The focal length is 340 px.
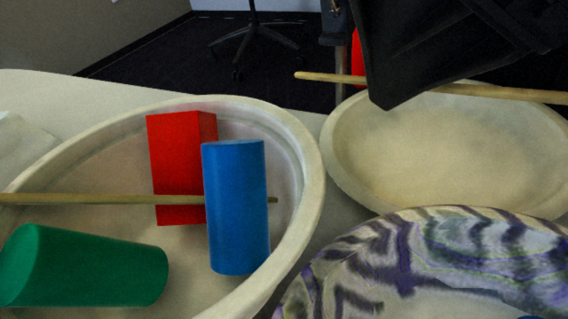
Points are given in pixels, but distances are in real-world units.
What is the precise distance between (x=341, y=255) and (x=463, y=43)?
0.310ft

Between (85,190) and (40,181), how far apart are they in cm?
2.3

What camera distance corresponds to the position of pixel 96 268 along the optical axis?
133 millimetres

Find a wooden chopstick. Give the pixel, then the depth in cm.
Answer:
[171, 199], 16.8 cm

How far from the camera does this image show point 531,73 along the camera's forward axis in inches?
11.23

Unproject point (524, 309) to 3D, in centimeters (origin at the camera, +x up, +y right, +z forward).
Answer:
(-6.2, 9.9, 13.9)

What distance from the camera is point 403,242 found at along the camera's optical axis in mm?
142

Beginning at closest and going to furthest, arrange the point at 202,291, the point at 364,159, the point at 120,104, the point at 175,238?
the point at 202,291, the point at 175,238, the point at 364,159, the point at 120,104

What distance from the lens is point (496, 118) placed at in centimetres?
23.6

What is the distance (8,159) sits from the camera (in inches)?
10.04

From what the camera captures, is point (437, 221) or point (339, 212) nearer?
point (437, 221)

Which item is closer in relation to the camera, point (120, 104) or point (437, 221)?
point (437, 221)

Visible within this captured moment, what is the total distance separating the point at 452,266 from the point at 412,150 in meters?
0.097

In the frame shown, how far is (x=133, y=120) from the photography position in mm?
203

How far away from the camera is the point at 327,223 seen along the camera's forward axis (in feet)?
0.638

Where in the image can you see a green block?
[31, 265]

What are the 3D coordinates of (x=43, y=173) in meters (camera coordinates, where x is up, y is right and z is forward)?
(-0.007, -0.124, 0.175)

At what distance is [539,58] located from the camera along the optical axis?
276mm

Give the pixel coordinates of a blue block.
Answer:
(246, 227)

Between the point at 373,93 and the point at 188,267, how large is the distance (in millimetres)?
131
